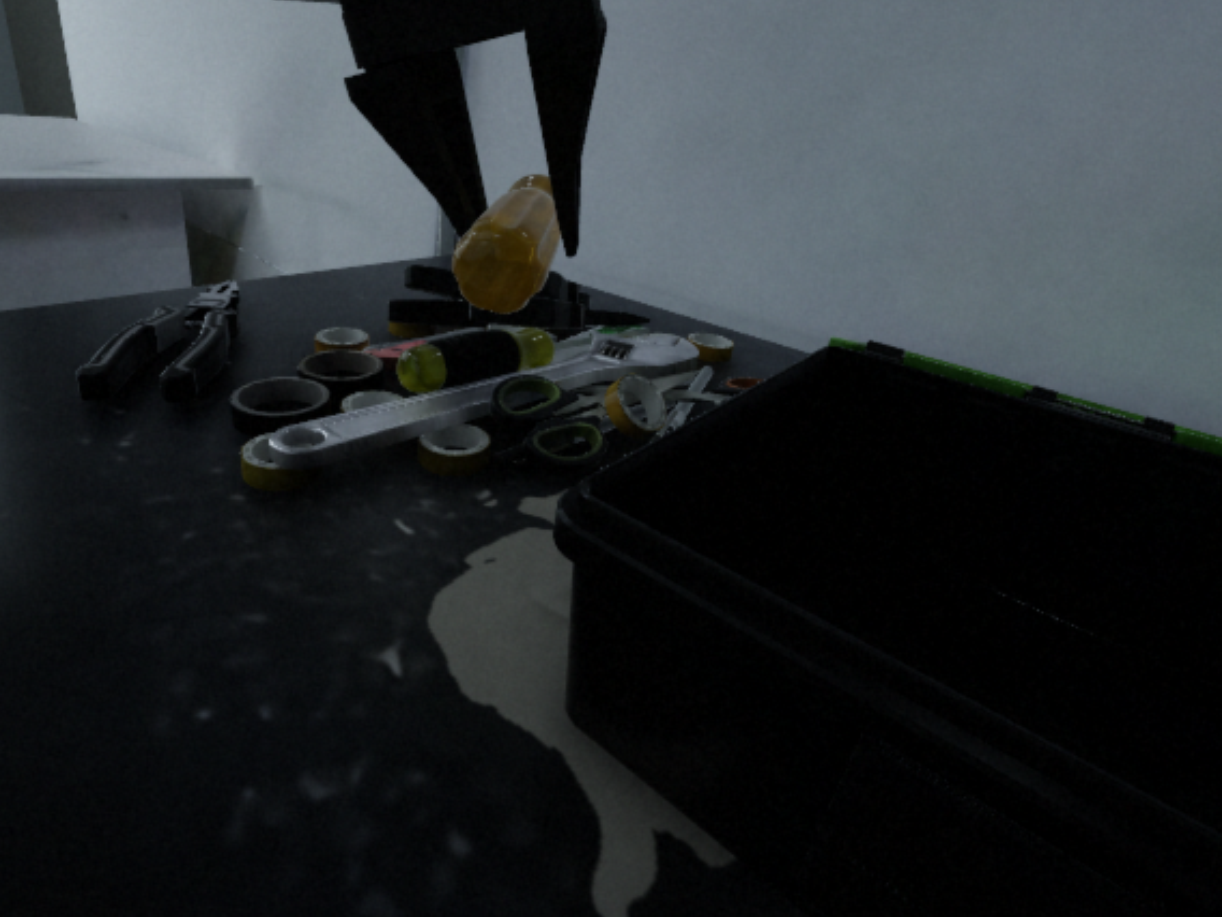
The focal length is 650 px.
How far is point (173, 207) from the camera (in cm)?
109.4
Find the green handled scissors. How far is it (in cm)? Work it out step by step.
Position in the image: (575, 427)
Edges: (488, 410), (606, 439)
Span in pixels = √((606 − 488)² + (439 − 410)²) = 122 px
Real span ≈ 6.3 cm
Depth = focal length × real span / span in pixels = 650 × 6.3 / 122 = 33.6 cm
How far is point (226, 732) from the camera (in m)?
0.181
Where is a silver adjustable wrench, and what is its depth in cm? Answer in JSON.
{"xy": [416, 420], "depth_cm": 31.5}
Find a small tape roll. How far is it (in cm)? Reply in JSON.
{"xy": [250, 459], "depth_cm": 29.1}
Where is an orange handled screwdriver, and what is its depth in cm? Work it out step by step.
Position in the image: (504, 240)
Edges: (482, 213), (546, 277)
Span in pixels = √((546 − 482)² + (277 − 213)²) = 91 px
Real span ≈ 2.7 cm
Depth = focal length × real span / span in pixels = 650 × 2.7 / 91 = 19.3 cm
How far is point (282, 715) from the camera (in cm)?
18.7
